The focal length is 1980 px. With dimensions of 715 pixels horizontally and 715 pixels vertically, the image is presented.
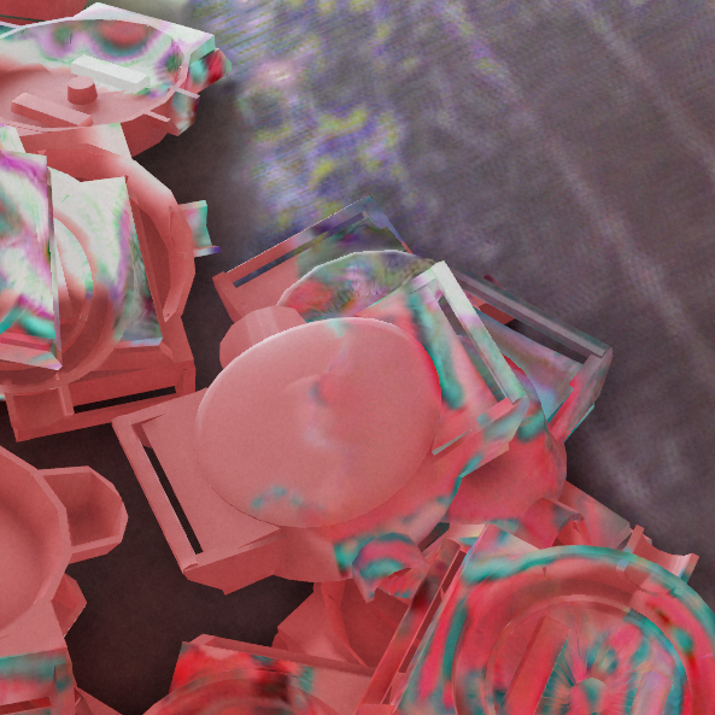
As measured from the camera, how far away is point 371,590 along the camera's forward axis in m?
0.299

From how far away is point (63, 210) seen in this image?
34.9 centimetres

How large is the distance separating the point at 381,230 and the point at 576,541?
80 millimetres

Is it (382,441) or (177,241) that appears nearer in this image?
(382,441)

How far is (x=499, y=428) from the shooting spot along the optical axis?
1.003 ft

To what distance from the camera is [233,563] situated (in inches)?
11.80

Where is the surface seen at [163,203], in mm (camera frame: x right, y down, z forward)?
(-36, -29, 367)

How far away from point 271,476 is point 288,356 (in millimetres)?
24

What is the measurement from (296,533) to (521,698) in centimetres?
4.3

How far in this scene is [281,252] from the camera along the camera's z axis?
368 mm

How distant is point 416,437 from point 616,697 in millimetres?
50

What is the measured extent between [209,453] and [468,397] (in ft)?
0.136

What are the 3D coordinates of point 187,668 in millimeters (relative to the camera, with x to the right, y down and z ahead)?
(-26, 47, 300)

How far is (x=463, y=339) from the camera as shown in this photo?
0.332 metres

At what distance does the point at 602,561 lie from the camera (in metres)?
0.295

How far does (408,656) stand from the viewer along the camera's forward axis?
314mm

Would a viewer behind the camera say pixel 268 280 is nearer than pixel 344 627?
No

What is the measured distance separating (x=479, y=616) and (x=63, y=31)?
183mm

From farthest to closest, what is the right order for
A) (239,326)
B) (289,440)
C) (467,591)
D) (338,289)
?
(338,289) → (239,326) → (289,440) → (467,591)

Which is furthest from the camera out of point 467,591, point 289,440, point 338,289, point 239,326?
point 338,289

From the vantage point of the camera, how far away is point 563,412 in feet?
1.054

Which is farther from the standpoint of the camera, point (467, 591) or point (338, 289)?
point (338, 289)

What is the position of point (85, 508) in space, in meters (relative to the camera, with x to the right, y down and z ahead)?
(-0.041, 0.023, 0.297)
